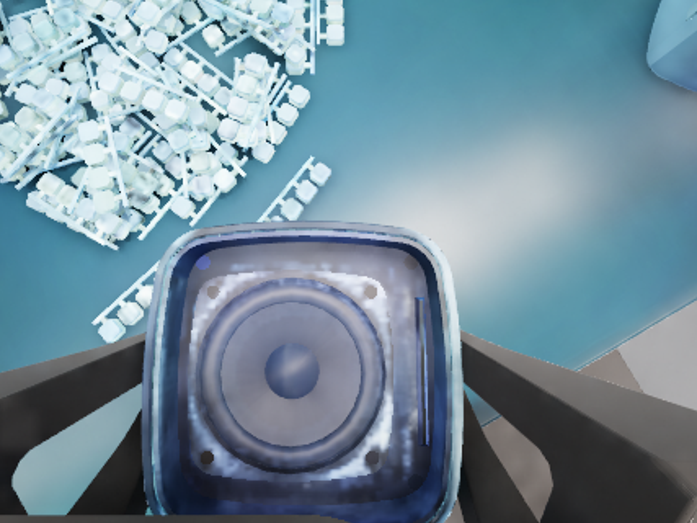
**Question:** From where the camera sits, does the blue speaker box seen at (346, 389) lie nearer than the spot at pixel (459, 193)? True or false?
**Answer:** True.

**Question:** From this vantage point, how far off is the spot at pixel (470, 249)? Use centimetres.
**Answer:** 19.9 centimetres.

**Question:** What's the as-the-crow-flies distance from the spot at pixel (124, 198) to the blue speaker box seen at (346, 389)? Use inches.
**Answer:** 6.2 inches.

